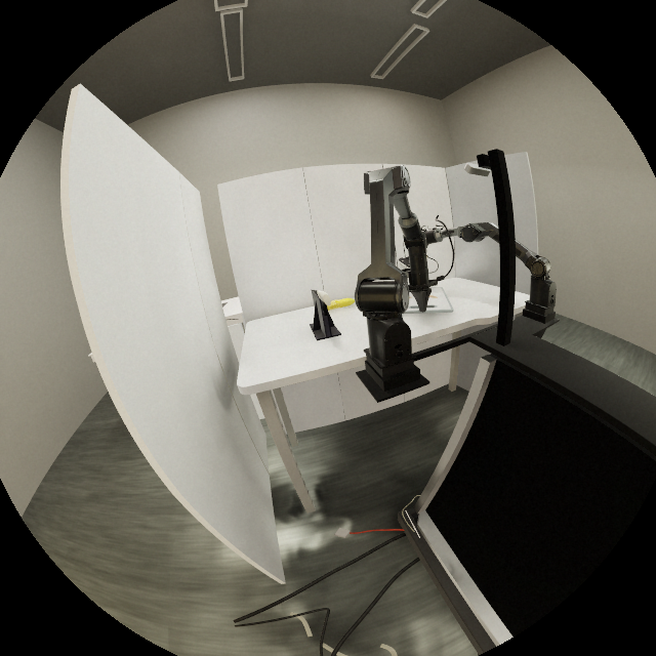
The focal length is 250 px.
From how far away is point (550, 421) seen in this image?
0.337 m

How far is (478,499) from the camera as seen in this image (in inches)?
18.77

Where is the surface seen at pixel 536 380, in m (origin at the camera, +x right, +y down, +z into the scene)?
(0.447, 0.113, 0.392)

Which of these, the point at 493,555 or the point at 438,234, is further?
the point at 438,234

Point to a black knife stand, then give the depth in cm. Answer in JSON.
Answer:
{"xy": [319, 330], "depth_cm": 82.7}

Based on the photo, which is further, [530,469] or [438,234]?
[438,234]

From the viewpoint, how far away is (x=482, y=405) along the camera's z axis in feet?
1.763

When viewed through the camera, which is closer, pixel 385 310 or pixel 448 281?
pixel 385 310

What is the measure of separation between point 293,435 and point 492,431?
1.032 meters

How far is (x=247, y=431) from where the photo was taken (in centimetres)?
99.4

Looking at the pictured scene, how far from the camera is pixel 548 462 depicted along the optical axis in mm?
315

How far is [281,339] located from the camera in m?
0.818

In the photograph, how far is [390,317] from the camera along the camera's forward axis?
45.1cm

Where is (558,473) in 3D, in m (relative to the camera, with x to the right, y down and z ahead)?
(0.468, 0.295, 0.285)

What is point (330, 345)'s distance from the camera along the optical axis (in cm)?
71.1

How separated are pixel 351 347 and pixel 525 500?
0.616m

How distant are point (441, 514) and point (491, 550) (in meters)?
0.241

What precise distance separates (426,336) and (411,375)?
0.252m
